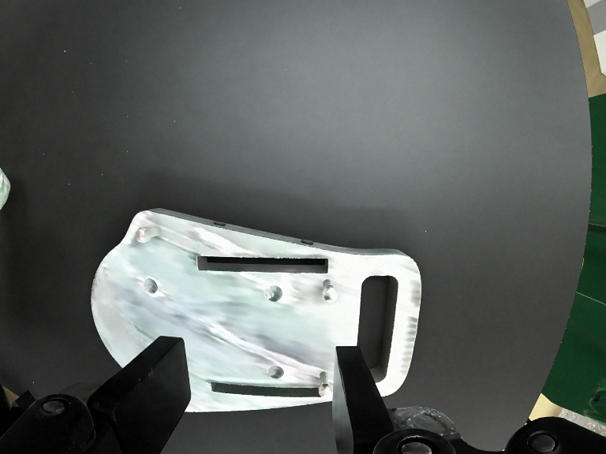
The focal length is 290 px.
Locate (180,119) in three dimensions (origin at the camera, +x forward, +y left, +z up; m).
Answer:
(0.213, 0.099, 0.087)

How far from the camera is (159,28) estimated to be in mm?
202

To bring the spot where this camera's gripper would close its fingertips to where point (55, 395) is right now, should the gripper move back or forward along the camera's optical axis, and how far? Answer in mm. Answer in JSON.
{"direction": "back", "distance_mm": 43}

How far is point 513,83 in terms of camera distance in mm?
207

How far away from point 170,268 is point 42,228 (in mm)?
178

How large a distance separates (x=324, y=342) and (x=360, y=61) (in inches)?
8.81

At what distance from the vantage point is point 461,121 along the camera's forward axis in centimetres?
21.3

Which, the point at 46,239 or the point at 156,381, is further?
the point at 46,239

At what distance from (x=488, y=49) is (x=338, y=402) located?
30.3cm

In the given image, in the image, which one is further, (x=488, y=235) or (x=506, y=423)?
(x=506, y=423)

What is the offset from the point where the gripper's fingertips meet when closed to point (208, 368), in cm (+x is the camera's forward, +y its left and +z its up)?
(14.1, 6.5, -7.7)

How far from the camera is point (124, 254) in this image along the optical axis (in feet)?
0.670

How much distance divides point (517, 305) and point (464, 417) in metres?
0.143

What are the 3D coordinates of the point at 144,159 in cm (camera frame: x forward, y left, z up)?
(21.7, 13.2, 5.6)

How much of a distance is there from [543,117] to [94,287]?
45.2cm

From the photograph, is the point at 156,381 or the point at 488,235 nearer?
the point at 156,381

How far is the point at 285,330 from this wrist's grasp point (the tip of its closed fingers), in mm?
141

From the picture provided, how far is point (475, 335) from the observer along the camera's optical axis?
237 millimetres

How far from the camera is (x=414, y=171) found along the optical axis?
0.218 metres

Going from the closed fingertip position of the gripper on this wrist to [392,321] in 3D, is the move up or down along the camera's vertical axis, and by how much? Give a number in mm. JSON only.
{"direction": "down", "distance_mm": 33}

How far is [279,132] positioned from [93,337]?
277mm

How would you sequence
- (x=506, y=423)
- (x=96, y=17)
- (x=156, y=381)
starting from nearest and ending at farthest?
(x=156, y=381)
(x=96, y=17)
(x=506, y=423)

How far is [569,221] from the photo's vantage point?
0.731 ft

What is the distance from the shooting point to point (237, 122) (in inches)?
8.43

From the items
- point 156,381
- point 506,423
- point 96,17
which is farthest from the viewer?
point 506,423

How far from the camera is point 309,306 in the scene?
0.208m

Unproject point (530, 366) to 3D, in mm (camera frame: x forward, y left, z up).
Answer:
(244, -266, -164)
